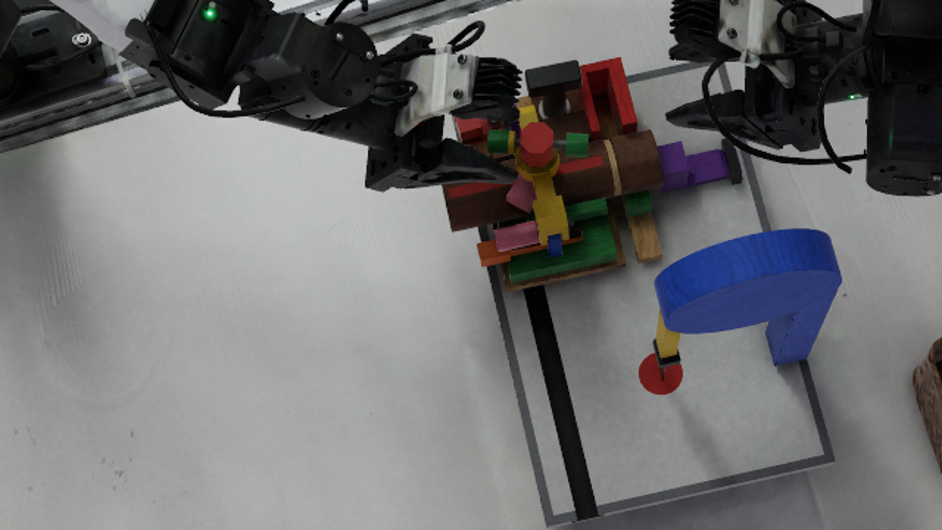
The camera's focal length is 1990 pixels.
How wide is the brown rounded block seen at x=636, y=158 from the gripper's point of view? 3 cm.
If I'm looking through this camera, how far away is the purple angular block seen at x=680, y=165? 153 cm.
